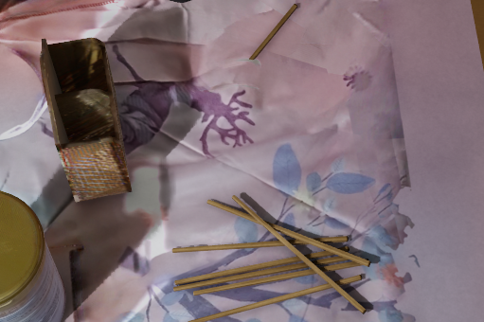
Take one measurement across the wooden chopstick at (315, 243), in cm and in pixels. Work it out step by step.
Physical span ≈ 12.7 cm
Opposite edges: (269, 225), (370, 264)
Apparent span = √((370 - 269)² + (264 - 225)²) = 108 px
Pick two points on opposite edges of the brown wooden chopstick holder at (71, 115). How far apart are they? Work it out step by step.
Physical span ≈ 19.2 cm
Opposite edges: (70, 40), (99, 197)
Apparent span = √((99 - 70)² + (197 - 40)²) = 160 px
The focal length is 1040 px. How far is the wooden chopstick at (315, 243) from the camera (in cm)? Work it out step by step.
Depth = focal length × physical span / apparent span = 1040 × 12.7 / 108 = 122.3 cm
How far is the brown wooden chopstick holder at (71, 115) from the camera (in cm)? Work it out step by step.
Depth = focal length × physical span / apparent span = 1040 × 19.2 / 160 = 124.8 cm
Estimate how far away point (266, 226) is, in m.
1.229
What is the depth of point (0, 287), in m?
1.031
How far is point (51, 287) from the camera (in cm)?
112.1
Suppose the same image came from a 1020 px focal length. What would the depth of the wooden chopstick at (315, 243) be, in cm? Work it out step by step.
Depth = focal length × physical span / apparent span = 1020 × 12.7 / 108 = 119.9 cm
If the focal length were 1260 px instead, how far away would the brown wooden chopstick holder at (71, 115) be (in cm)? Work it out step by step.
Depth = focal length × physical span / apparent span = 1260 × 19.2 / 160 = 151.2 cm
